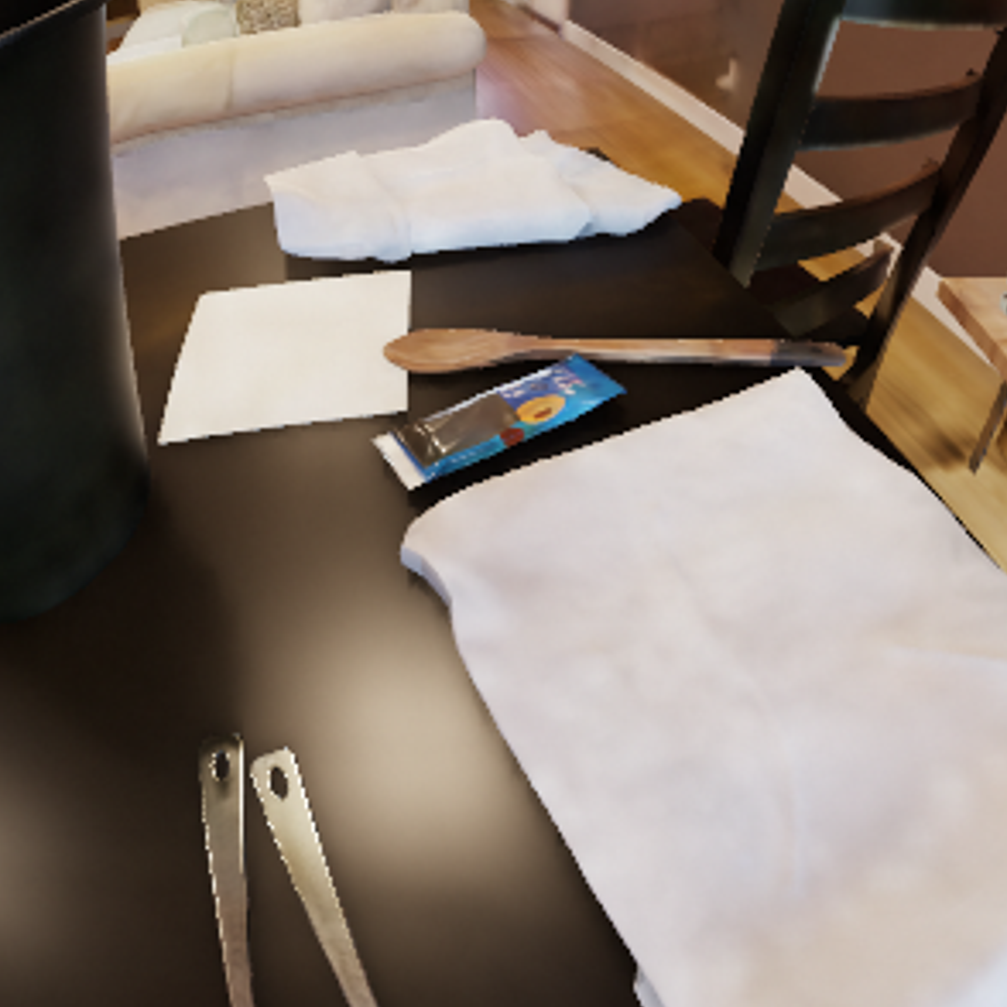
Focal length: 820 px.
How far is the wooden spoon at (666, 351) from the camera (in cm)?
53.7
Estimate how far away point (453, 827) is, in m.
0.30
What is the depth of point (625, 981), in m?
0.26
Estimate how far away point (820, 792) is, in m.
0.30
